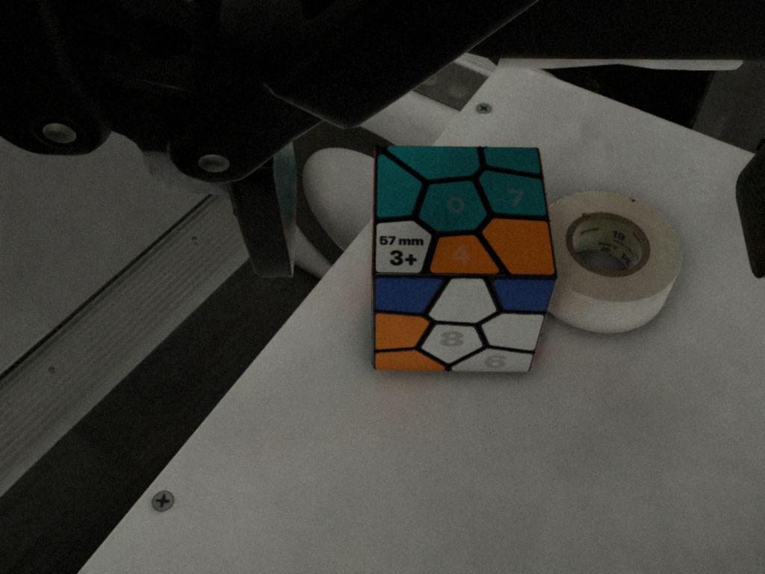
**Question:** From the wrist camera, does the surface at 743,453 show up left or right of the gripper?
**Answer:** Hmm, right.

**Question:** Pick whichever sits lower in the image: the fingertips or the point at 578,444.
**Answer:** In the image, the point at 578,444 appears lower than the fingertips.

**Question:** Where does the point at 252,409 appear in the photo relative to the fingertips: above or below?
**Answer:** In the photo, the point at 252,409 is below the fingertips.

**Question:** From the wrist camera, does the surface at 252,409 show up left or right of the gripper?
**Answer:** Hmm, left.

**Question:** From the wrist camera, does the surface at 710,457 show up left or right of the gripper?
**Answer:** Hmm, right.

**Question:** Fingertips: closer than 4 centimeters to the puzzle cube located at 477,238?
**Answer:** nope

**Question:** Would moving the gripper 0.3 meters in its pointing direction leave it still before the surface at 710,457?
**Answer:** nope

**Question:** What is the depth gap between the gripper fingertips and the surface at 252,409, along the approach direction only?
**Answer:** 0.133 meters.

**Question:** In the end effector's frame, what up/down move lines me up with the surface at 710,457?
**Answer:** For the arm to point straight at the surface at 710,457, its up/down shift in gripper coordinates is 0.011 meters down.

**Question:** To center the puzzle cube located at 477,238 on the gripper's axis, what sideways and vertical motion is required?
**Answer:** The gripper should go 0.006 meters right and 0.048 meters up.

